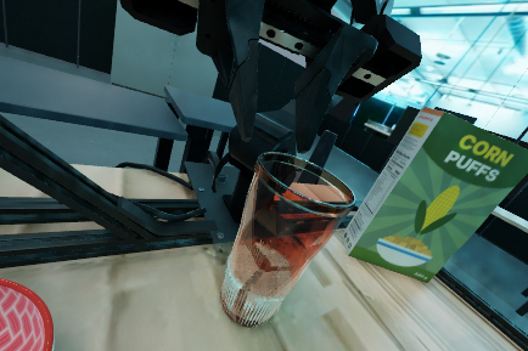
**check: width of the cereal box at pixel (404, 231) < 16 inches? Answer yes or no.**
yes

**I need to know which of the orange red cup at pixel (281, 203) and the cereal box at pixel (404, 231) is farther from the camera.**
the cereal box

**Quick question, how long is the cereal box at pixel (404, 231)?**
10.5 inches

